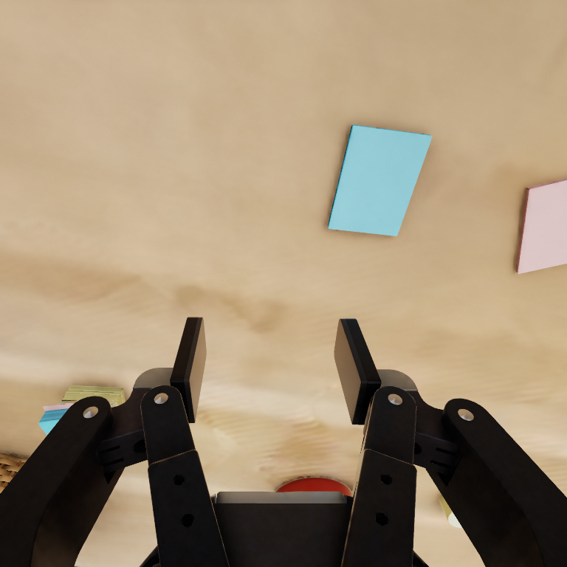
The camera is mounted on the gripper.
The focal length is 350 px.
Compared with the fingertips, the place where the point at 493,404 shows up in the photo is lower.
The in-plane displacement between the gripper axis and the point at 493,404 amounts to 17 centimeters right and 12 centimeters down.
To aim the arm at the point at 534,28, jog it 11 centimeters right and 11 centimeters up.
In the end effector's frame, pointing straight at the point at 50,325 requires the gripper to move down.
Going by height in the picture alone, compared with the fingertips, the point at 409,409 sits lower.
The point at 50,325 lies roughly 16 centimeters from the fingertips.
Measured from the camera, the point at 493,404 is 27 centimeters away.
